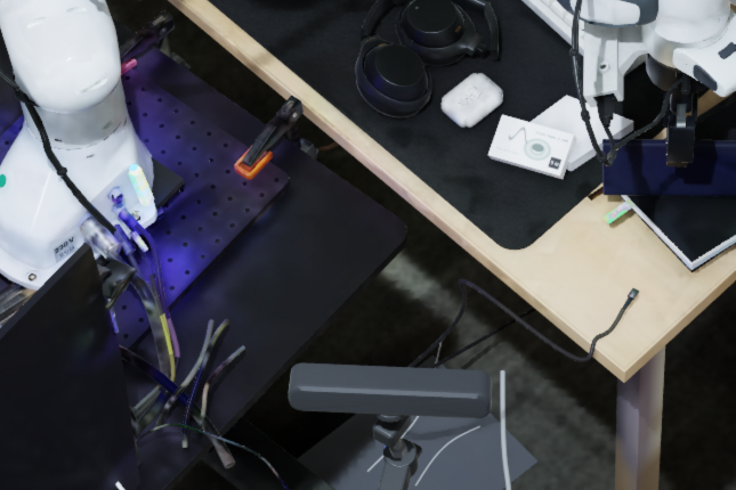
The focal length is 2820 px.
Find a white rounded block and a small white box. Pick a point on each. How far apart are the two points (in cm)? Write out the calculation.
White rounded block: pixel (471, 99), depth ≈ 316.0 cm
Small white box: pixel (530, 148), depth ≈ 311.1 cm
Gap across the image ≈ 8.1 cm
Depth gap = 316.0 − 311.1 = 4.9 cm
Straight-line distance = √(gap across the image² + depth gap²) = √(8.1² + 4.9²) = 9.5 cm
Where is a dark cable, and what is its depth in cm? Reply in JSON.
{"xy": [546, 340], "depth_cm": 302.2}
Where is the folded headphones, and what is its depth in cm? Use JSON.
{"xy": [435, 34], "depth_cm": 318.1}
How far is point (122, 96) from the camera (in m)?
3.020
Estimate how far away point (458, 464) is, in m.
3.761
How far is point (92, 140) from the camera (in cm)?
300.9
